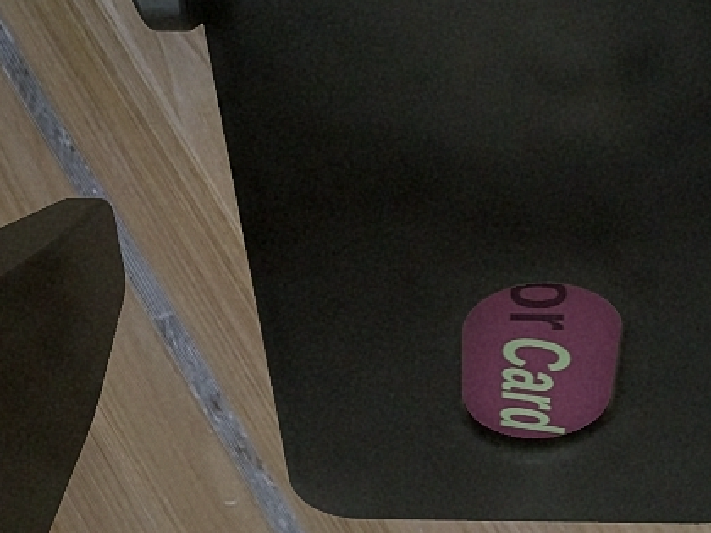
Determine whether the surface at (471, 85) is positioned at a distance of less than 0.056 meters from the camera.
no
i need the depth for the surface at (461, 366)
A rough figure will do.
I'd estimate 0.13 meters.
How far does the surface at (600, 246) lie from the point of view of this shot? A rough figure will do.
Around 0.12 meters.
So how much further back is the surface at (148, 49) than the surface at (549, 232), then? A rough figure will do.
0.39 meters behind.
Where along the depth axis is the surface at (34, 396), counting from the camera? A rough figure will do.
Its depth is about 0.10 meters.
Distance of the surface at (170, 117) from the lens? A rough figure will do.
Roughly 0.51 meters.
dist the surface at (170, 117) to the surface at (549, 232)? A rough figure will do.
Roughly 0.41 meters in a straight line.
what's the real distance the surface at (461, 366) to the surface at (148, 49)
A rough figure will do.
About 0.40 meters apart.
